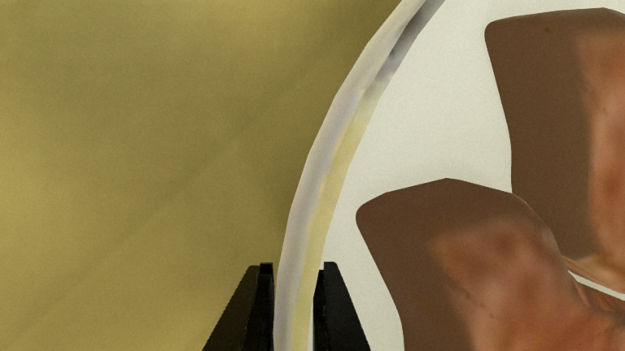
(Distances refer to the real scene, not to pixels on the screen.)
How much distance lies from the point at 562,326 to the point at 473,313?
39 mm

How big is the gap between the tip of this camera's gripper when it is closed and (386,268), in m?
0.03

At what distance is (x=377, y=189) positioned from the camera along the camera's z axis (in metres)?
0.12

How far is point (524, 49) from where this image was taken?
0.11 metres

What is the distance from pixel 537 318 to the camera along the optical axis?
0.12 metres

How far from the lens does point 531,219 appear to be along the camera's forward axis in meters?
0.12

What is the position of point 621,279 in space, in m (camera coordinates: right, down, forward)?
(0.100, 0.034, 0.144)

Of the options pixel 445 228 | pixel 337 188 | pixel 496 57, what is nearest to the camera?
pixel 337 188

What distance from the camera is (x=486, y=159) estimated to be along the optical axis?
13.5cm

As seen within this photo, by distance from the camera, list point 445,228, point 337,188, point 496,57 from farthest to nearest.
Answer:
point 496,57 > point 445,228 > point 337,188

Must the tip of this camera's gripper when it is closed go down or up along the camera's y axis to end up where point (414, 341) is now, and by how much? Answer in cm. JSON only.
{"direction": "down", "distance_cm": 2.3}

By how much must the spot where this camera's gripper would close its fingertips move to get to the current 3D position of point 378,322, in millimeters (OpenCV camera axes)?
(23, 17, 26)

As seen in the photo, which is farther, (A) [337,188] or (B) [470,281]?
(B) [470,281]

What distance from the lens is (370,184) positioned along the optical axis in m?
0.12

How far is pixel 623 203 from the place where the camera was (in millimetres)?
133

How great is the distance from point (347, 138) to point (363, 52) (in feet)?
0.08

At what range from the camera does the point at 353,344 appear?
72mm

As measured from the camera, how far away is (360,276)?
122 millimetres

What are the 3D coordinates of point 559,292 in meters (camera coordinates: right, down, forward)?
(0.070, 0.033, 0.127)

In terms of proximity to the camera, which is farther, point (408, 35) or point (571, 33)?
point (571, 33)

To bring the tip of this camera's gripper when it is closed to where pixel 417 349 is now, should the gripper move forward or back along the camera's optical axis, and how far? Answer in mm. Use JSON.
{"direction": "forward", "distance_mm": 25}

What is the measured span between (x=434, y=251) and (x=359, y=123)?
0.137ft

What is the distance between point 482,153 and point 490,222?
31 millimetres

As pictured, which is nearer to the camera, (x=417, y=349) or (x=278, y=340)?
(x=278, y=340)

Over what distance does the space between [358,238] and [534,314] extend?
54mm

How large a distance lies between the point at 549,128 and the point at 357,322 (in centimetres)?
8.1

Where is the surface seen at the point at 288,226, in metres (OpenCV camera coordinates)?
(-0.005, 0.010, 0.092)
